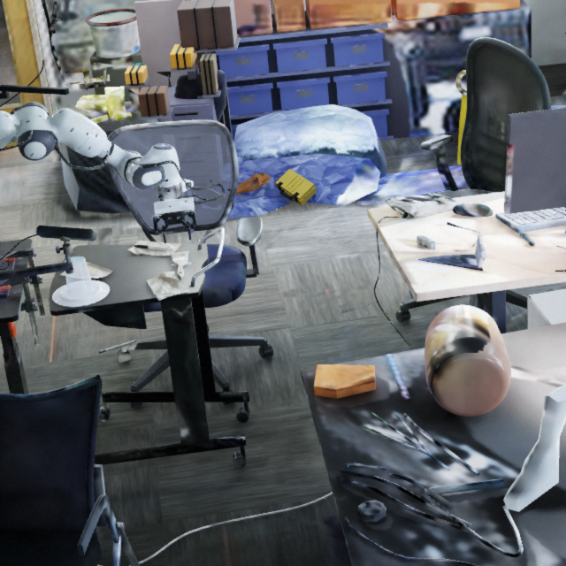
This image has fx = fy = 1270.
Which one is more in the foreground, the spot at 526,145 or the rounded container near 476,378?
The rounded container near 476,378.
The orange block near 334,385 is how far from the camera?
3.76 meters.
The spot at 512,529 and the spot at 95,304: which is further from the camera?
The spot at 95,304.
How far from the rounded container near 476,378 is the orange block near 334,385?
0.46 meters.
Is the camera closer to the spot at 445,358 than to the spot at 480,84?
Yes.
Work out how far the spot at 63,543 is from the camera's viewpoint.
3.40 meters.
